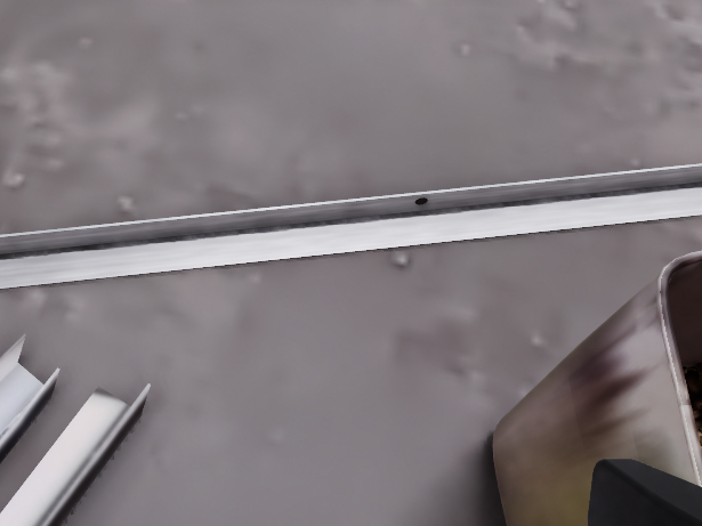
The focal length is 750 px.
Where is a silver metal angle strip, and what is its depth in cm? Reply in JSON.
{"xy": [591, 210], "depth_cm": 36.9}
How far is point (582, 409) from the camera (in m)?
0.219
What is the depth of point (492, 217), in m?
0.367
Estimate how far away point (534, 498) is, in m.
0.262
